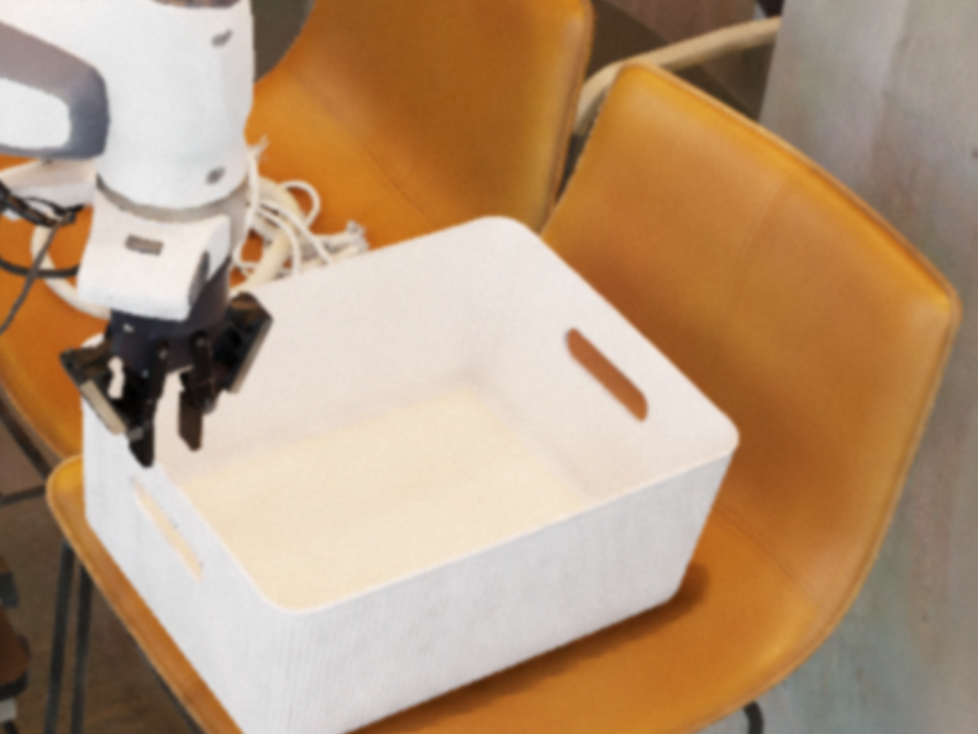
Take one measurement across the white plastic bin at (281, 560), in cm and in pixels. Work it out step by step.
Actual span ≈ 41.7 cm
Opposite edges: (129, 579), (666, 360)
Span in pixels = sqrt((666 - 129)^2 + (579 - 360)^2) = 580 px
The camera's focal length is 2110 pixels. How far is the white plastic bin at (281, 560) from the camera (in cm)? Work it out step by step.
Distance from the camera = focal length * actual span / span in pixels = 2110 * 41.7 / 580 = 151.7 cm
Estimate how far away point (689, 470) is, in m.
1.42
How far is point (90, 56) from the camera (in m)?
1.12
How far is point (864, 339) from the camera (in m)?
1.44
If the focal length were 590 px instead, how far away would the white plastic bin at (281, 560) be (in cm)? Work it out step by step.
Distance from the camera = focal length * actual span / span in pixels = 590 * 41.7 / 580 = 42.4 cm
